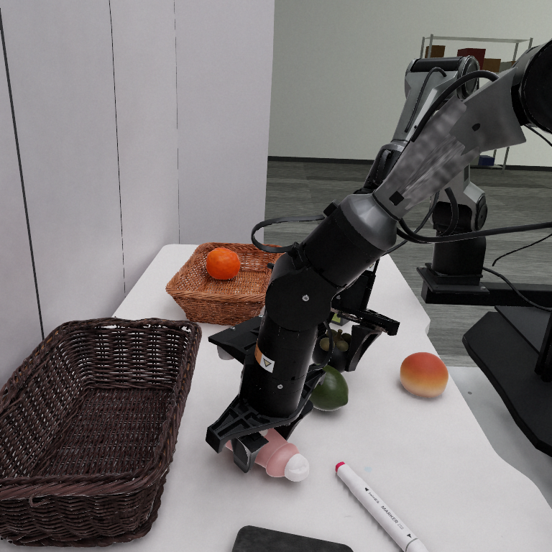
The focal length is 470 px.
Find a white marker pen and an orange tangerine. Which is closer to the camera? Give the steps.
White marker pen: at (365, 491), depth ~ 49.8 cm
Orange tangerine: at (224, 264), depth ~ 98.3 cm
Comparison: 49.8 < 98.3
Closer: white marker pen
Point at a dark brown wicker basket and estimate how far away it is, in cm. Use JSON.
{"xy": [111, 519], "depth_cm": 42.0}
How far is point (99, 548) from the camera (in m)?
0.44
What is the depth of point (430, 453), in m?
0.58
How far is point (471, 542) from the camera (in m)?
0.46
